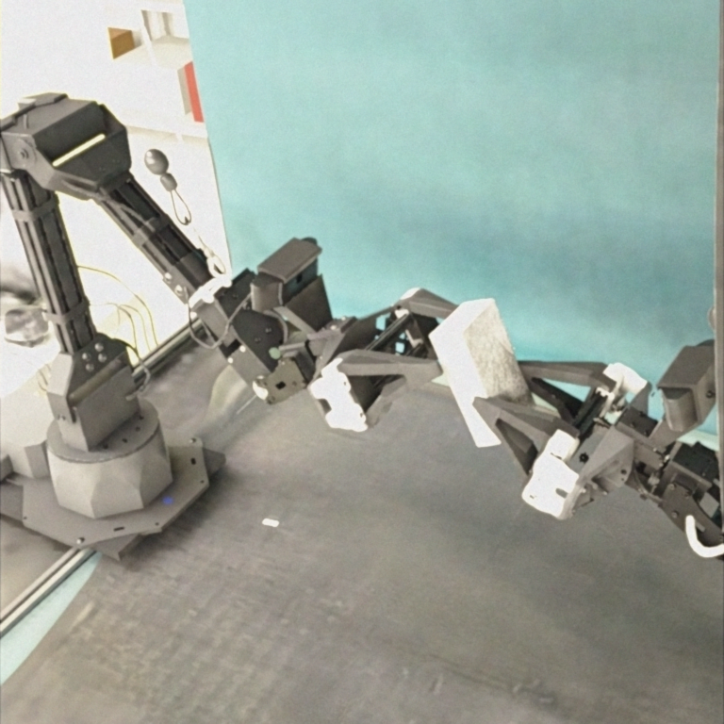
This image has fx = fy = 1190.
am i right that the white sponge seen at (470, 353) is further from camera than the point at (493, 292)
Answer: No.
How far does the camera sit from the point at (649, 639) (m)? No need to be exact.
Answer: 1.1 m.
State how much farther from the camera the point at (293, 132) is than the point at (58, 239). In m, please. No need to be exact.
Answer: 0.3 m.
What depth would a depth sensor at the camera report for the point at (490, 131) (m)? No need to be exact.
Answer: 1.3 m.
